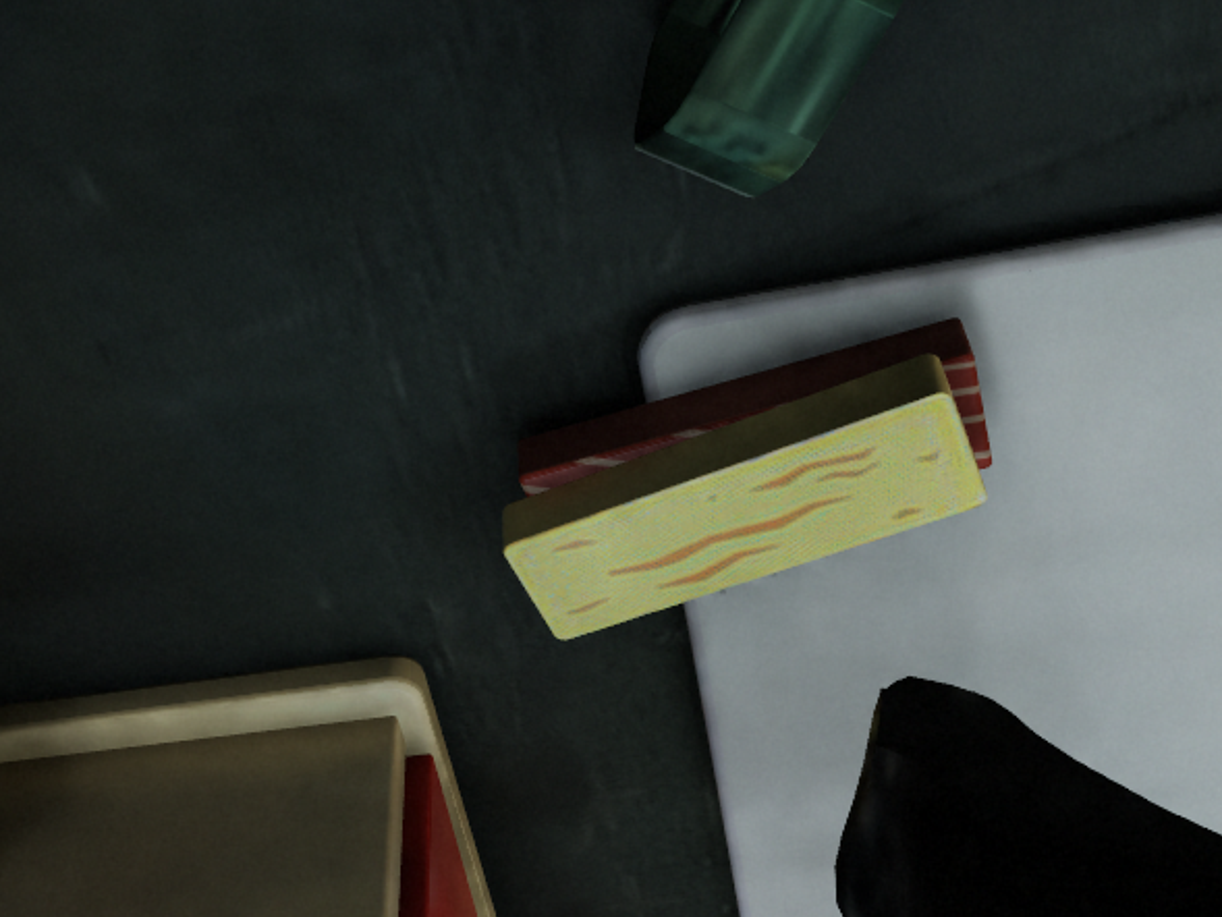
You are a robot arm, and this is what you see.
How wide is the yellow block @ x=702, y=532, so I know how far to open the claw?
a: 1.3 centimetres
b: 2.7 centimetres
c: 0.6 centimetres
b: 2.7 centimetres
Give the true size of the yellow block @ x=702, y=532 along its longest axis.
a: 7.5 centimetres
b: 5.4 centimetres
a: 7.5 centimetres
Compute the depth of the yellow block @ x=702, y=532 in camera coordinates.
a: 47.7 centimetres
b: 28.3 centimetres
b: 28.3 centimetres
I'd like the distance from the camera to the reddish brown slab @ x=652, y=434.
a: 14.4 centimetres
b: 20.3 centimetres
c: 28.5 centimetres
d: 10.2 centimetres
c: 28.5 centimetres
